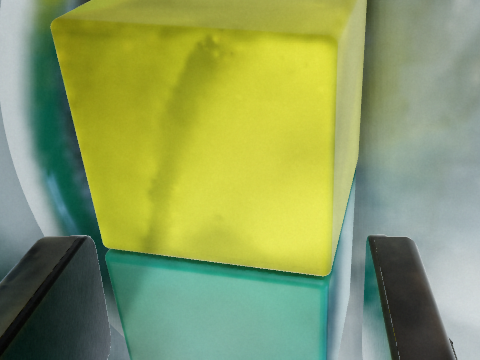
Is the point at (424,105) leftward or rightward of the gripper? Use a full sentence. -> Measured against the claw, the point at (424,105) lies right.
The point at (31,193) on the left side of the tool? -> yep
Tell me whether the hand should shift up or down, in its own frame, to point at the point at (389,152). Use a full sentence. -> For pointing at the point at (389,152), the required vertical shift in the gripper's frame is up.
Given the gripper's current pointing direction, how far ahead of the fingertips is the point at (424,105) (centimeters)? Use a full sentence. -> Along where the gripper points, the separation between its tips and the point at (424,105) is 0.8 cm.
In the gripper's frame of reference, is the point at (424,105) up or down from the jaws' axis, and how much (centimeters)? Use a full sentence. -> In gripper coordinates, the vertical correction needed to align with the point at (424,105) is 2.6 cm up.
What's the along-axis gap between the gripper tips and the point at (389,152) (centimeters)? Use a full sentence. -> Ignoring sideways offset, the point at (389,152) is ahead of the fingertips along the gripper's axis by 1.0 cm.
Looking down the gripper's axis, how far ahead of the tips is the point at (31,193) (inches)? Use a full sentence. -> Projected onto the approach axis, the distance from the fingertips to the point at (31,193) comes to 0.5 in.
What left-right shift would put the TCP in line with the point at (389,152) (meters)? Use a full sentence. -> Taken left-right from the claw, the point at (389,152) is located 0.024 m right.
